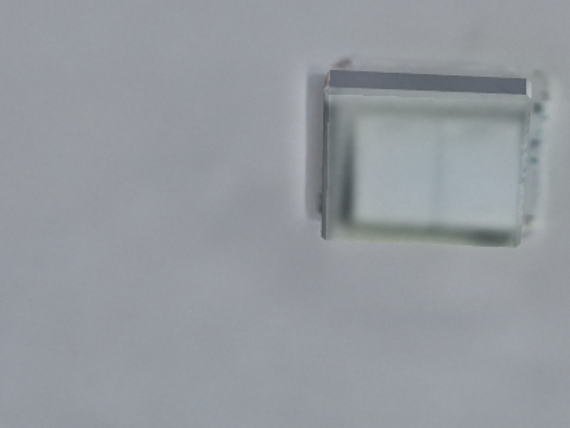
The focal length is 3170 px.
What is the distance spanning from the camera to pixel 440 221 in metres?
1.321

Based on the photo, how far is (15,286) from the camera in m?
1.379

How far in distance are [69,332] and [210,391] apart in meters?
0.070

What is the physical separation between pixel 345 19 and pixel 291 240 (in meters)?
0.122

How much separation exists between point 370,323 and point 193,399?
0.309ft

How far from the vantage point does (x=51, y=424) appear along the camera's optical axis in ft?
4.706

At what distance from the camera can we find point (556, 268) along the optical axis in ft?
4.432

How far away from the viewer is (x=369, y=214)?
132.0cm

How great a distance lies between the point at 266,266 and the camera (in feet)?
4.467

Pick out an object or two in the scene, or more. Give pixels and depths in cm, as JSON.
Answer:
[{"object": "wall switch", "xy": [391, 155], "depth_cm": 129.8}]

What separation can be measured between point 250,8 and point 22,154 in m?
0.126

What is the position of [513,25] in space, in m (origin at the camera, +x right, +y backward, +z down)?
(0.091, -1.266, -0.075)

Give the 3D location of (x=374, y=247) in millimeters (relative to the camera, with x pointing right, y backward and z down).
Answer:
(38, -1350, 14)

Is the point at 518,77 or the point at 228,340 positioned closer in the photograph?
the point at 518,77

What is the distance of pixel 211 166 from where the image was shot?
1326 millimetres

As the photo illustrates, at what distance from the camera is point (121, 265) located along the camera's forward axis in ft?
4.484
